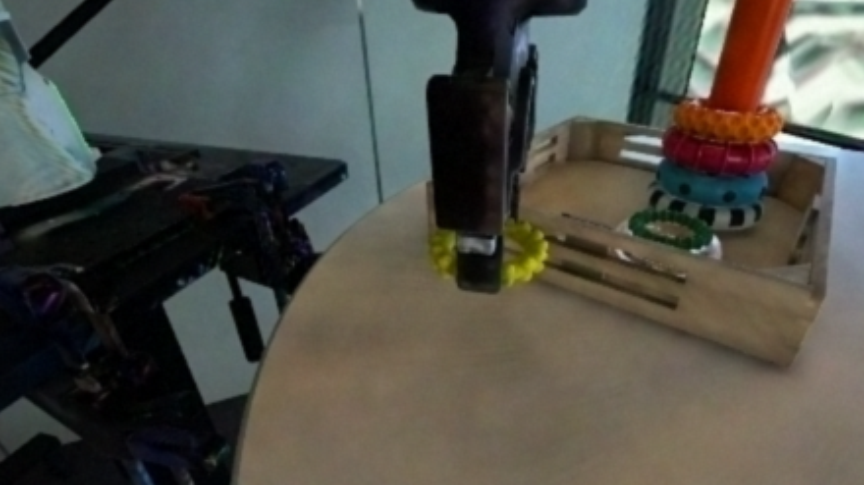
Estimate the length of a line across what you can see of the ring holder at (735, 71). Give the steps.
Physical size ≈ 4.0 cm
Opposite edges: (724, 36), (775, 53)
Size in the image = √((775 - 724)² + (53 - 36)²) = 54 px
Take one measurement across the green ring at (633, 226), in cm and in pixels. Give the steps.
Physical size ≈ 6.2 cm
Opposite edges: (632, 216), (712, 238)
Size in the image = √((712 - 632)² + (238 - 216)²) = 83 px
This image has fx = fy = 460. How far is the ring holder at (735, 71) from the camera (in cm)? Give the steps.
Distance = focal length · physical size / size in the image = 460 · 4.0 / 54 = 34.1 cm
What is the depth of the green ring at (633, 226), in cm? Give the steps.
Distance = focal length · physical size / size in the image = 460 · 6.2 / 83 = 34.4 cm
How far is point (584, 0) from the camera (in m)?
0.184
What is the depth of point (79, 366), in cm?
31.9
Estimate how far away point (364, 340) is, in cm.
29.3
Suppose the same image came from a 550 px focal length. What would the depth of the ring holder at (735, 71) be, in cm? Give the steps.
Distance = focal length · physical size / size in the image = 550 · 4.0 / 54 = 40.7 cm
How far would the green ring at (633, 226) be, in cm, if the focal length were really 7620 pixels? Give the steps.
Distance = focal length · physical size / size in the image = 7620 · 6.2 / 83 = 569.2 cm
